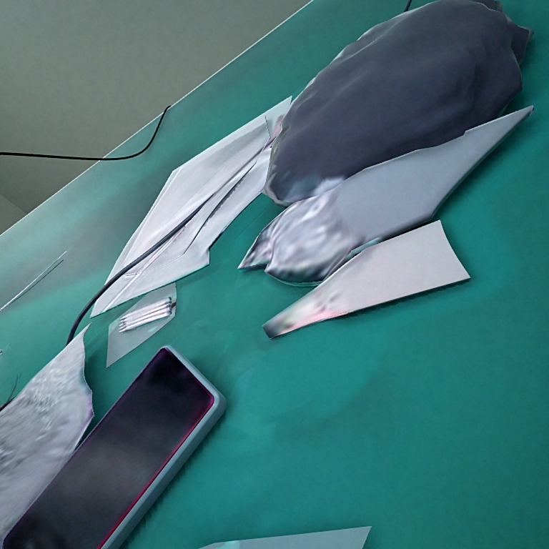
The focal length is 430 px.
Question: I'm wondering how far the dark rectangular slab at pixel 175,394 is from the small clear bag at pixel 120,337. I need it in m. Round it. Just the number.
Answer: 0.16

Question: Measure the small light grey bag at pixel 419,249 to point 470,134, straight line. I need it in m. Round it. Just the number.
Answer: 0.08

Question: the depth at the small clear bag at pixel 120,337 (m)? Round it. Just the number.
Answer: 0.41

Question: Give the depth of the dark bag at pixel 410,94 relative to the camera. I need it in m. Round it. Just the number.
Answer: 0.27

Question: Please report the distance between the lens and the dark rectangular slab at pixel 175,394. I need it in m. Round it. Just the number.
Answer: 0.27

